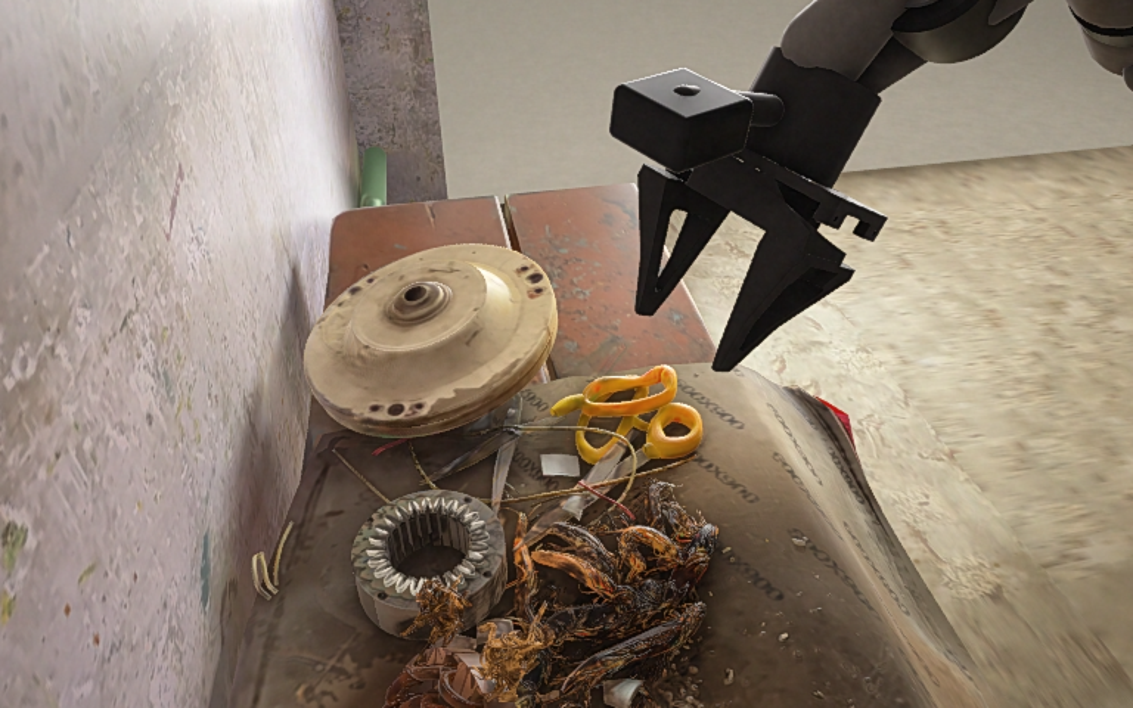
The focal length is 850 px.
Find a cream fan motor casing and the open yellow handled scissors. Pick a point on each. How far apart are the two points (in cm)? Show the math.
Cream fan motor casing: pixel (366, 354), depth ≈ 63.3 cm
Open yellow handled scissors: pixel (658, 401), depth ≈ 63.9 cm
Offset across the image ≈ 22.0 cm
Depth offset = 63.9 - 63.3 = 0.6 cm
Distance = √(offset across the image² + depth offset²) = √(22.0² + 0.6²) = 22.0 cm
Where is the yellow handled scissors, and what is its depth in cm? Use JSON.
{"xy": [664, 450], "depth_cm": 61.1}
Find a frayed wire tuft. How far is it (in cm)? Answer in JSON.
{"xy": [490, 667], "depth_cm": 34.6}
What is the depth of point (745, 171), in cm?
38.7
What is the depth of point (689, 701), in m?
0.474
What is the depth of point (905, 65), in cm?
38.9
